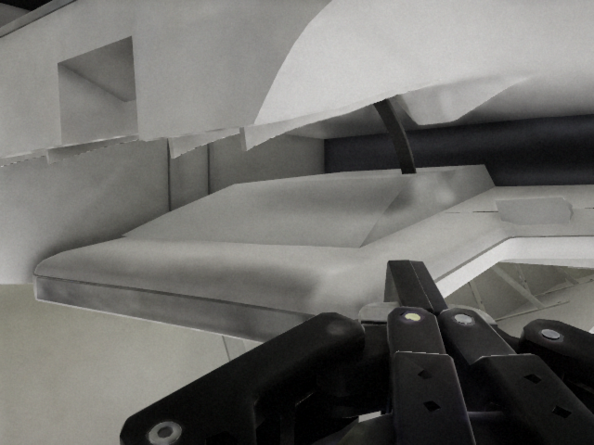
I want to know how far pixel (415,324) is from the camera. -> 12.0 centimetres.
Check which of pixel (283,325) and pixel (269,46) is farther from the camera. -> Pixel (283,325).
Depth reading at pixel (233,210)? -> 33.6 centimetres.
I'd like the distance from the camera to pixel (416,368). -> 9.6 centimetres.
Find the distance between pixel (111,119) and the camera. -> 20.8 centimetres.
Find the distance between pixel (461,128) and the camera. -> 45.8 centimetres.
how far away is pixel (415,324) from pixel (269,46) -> 7.5 centimetres.
